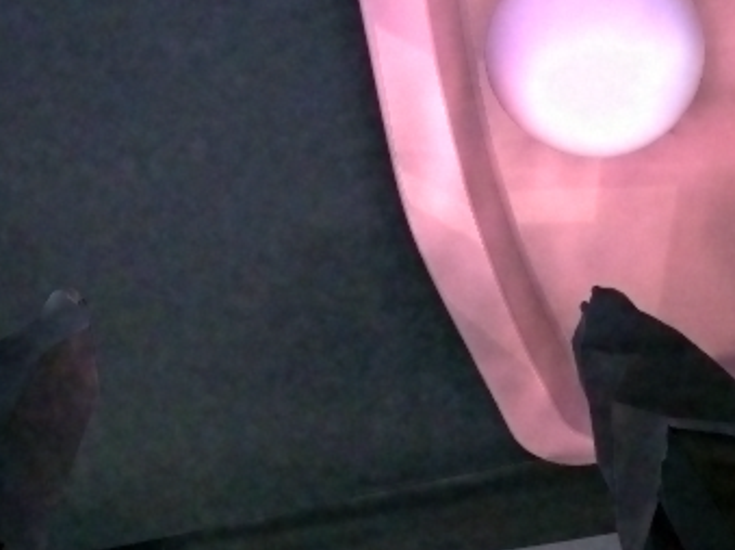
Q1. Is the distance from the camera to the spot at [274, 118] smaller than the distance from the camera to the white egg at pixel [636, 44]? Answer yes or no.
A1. no

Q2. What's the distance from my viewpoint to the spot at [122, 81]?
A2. 6.9 inches

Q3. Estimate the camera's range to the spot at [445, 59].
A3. 6.6 inches

